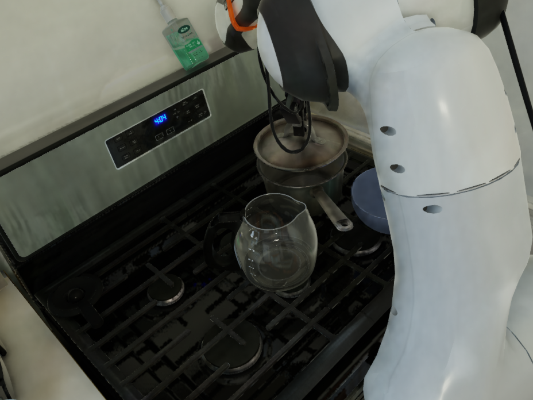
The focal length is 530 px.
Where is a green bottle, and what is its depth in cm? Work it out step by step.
Location: (186, 51)
Endpoints: (171, 20), (197, 64)
Span in pixels = √((197 - 171)² + (64 - 20)²) = 51 px
True span ≈ 10.9 cm
Depth = focal length · true span / span in pixels = 530 · 10.9 / 51 = 113.3 cm
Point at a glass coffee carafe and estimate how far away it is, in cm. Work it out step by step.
Location: (284, 248)
Endpoints: (214, 216), (315, 259)
Span in pixels = √((315 - 214)² + (259 - 216)²) = 110 px
True span ≈ 19.6 cm
Depth = focal length · true span / span in pixels = 530 · 19.6 / 110 = 94.4 cm
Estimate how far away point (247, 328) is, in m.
0.95
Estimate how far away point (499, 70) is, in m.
1.00
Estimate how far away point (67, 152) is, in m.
1.01
